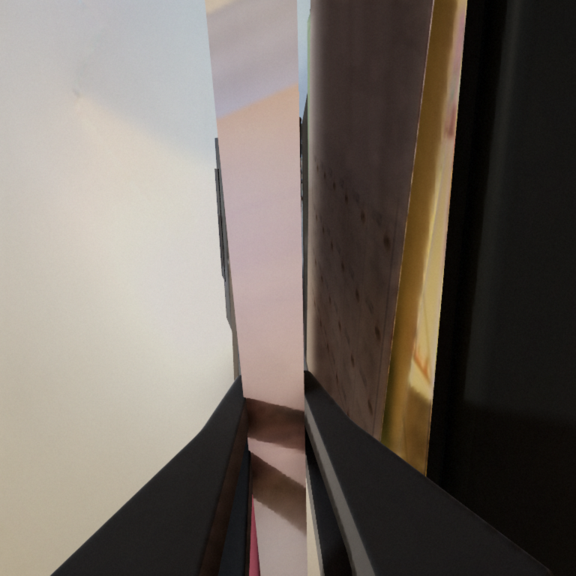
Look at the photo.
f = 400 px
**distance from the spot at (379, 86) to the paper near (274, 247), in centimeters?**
7.5 centimeters.

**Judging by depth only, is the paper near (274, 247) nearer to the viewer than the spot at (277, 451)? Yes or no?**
Yes.

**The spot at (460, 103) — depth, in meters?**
0.106 meters.

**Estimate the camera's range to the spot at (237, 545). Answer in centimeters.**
8.8 centimeters.

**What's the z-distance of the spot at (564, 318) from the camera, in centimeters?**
11.5 centimeters.

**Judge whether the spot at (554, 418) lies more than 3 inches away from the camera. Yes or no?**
Yes.

